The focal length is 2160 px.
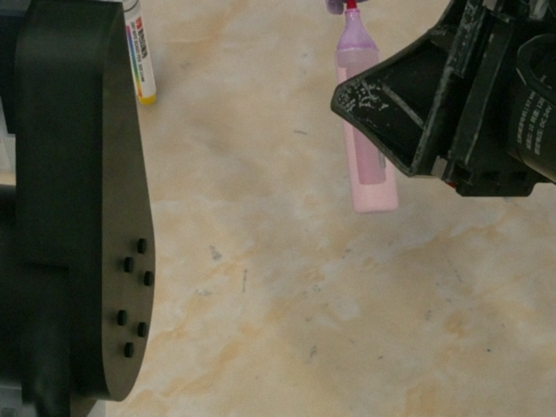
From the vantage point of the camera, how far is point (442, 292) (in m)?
1.081

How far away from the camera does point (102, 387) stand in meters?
0.640

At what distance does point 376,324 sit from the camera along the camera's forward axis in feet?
3.516

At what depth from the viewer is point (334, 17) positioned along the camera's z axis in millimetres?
1208

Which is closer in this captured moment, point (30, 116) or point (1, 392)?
point (30, 116)

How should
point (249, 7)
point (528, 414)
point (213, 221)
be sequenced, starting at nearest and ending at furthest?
point (528, 414)
point (213, 221)
point (249, 7)

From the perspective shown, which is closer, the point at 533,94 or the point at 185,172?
the point at 533,94

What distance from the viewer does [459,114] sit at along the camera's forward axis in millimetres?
948

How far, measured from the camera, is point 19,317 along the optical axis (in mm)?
632

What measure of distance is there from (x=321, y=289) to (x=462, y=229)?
8.1 cm

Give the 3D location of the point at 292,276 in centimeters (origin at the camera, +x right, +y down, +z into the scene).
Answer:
(0.8, 3.4, 109.5)

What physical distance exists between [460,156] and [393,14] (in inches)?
11.46

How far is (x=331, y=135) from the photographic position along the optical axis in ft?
3.783

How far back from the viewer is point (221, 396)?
3.451 ft

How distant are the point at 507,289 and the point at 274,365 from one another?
0.405 feet

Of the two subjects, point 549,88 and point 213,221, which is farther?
point 213,221

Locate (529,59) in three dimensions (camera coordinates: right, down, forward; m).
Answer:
(0.107, -0.064, 0.921)

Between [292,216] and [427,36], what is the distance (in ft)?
0.650

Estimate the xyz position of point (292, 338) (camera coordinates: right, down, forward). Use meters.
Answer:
(0.007, 0.065, 1.070)

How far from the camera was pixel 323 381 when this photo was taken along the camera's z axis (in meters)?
1.053

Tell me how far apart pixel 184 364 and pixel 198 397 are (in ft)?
0.071

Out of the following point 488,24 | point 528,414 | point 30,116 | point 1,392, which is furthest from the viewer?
point 528,414

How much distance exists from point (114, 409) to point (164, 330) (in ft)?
0.170
